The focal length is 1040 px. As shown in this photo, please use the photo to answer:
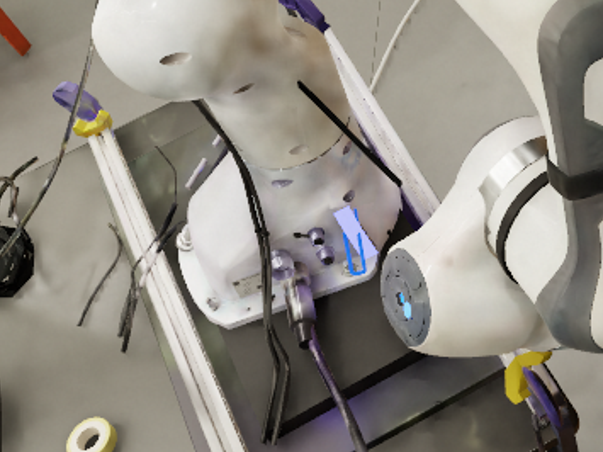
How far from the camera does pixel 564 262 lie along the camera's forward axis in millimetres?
599

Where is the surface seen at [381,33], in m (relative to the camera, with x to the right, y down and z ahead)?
(0.182, -0.443, 2.362)

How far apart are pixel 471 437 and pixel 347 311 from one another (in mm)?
160

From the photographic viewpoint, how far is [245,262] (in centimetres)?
94.9

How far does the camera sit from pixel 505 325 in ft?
2.31

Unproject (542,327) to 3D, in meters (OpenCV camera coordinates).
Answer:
(0.171, 0.072, 0.729)

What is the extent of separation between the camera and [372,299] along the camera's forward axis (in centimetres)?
95.4

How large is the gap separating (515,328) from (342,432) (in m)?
0.25

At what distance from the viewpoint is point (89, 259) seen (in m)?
1.13

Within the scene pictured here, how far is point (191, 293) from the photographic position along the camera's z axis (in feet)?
3.32

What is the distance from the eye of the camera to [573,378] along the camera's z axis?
1749mm

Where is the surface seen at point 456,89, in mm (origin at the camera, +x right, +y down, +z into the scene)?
(331, -293, 2198)

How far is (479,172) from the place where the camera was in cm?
68.2

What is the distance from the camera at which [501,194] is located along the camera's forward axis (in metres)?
0.66

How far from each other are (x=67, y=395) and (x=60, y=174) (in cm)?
29.2
